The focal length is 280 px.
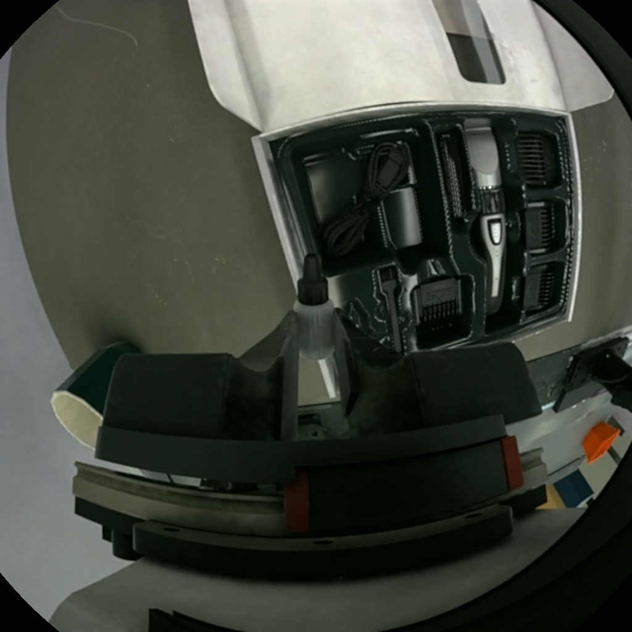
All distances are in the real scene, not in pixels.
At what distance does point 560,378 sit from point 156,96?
652 millimetres

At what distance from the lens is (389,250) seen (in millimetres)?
205

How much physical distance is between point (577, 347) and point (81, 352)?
2.427 feet

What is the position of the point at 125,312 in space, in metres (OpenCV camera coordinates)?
(-0.211, -0.004, 0.261)

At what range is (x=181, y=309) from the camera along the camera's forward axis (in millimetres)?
263

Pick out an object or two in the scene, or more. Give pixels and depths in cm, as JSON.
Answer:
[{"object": "black comb attachment", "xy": [542, 231], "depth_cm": 19.0}, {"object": "orange storage bin", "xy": [605, 437], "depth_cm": 39.4}, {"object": "black coiled cable", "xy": [389, 166], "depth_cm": 18.7}, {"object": "small black cleaning brush", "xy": [385, 284], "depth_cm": 20.8}, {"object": "small white oil bottle", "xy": [321, 344], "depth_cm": 14.3}]

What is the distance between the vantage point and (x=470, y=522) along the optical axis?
0.077ft

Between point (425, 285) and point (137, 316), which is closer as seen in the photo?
point (425, 285)

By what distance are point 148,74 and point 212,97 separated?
0.258ft

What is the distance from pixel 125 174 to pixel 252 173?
128mm

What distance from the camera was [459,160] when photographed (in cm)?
17.0

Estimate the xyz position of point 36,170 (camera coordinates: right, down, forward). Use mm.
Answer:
(-324, -169, 175)

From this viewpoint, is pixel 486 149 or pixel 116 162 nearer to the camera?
pixel 486 149

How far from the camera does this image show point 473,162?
0.17 m

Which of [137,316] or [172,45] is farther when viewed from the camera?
[137,316]

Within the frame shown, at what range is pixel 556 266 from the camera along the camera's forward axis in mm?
209

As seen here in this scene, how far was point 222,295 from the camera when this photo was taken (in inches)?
10.18

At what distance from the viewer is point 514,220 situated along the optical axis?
0.20 m
